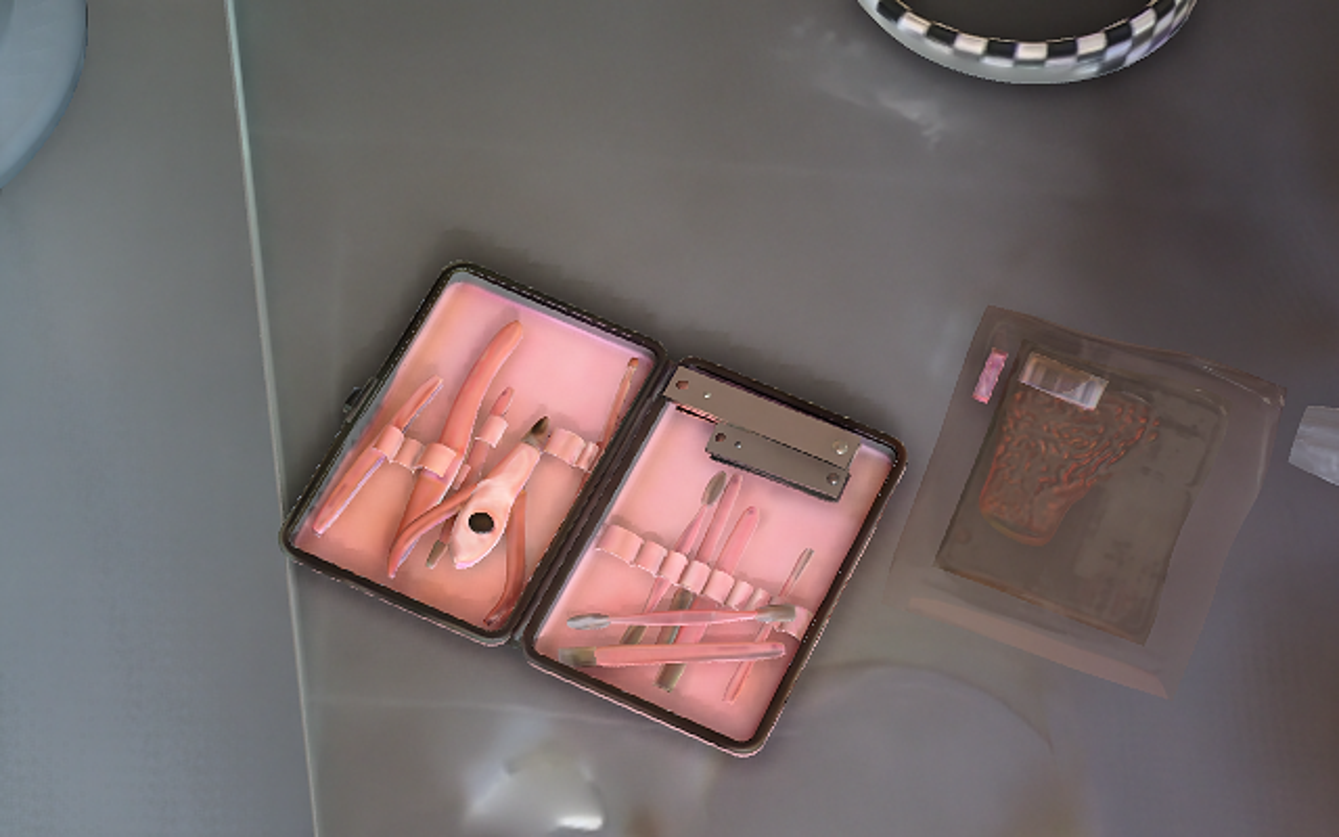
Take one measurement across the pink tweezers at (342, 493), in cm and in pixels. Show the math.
Actual size ≈ 4.4 cm
Opposite edges: (311, 532), (378, 450)
Apparent size = sqrt((378 - 311)^2 + (532 - 450)^2) = 106 px
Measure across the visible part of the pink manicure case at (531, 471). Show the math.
Actual size ≈ 20.9 cm
Opposite edges: (351, 392), (834, 605)
Apparent size = sqrt((834 - 351)^2 + (605 - 392)^2) = 528 px
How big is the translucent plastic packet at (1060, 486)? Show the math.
Actual size ≈ 12.2 cm
Opposite edges: (935, 444), (1231, 544)
Apparent size = sqrt((1231 - 935)^2 + (544 - 444)^2) = 312 px
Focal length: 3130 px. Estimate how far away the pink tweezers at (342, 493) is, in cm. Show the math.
Distance from the camera = focal length * actual size / apparent size = 3130 * 4.4 / 106 = 129.9 cm
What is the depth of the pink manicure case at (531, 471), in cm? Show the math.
Distance from the camera = focal length * actual size / apparent size = 3130 * 20.9 / 528 = 123.9 cm
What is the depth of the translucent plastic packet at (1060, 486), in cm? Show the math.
Distance from the camera = focal length * actual size / apparent size = 3130 * 12.2 / 312 = 122.4 cm
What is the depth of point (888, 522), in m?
1.227
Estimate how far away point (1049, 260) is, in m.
1.293
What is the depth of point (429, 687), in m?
1.186
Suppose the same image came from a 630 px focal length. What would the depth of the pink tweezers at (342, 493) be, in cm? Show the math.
Distance from the camera = focal length * actual size / apparent size = 630 * 4.4 / 106 = 26.2 cm
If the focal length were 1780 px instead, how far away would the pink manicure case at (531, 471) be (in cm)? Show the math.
Distance from the camera = focal length * actual size / apparent size = 1780 * 20.9 / 528 = 70.5 cm
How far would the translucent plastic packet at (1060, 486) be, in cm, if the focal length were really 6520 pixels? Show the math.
Distance from the camera = focal length * actual size / apparent size = 6520 * 12.2 / 312 = 254.9 cm
